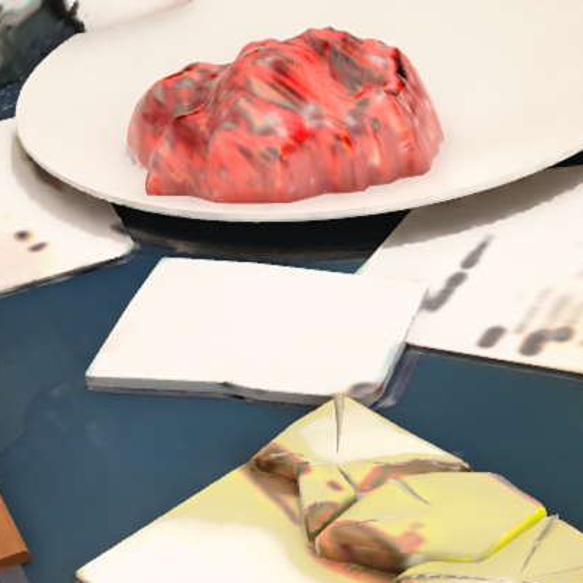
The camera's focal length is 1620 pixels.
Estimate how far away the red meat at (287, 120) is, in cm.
59.6
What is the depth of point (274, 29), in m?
0.720
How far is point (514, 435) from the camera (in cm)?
45.0
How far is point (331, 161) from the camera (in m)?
0.560
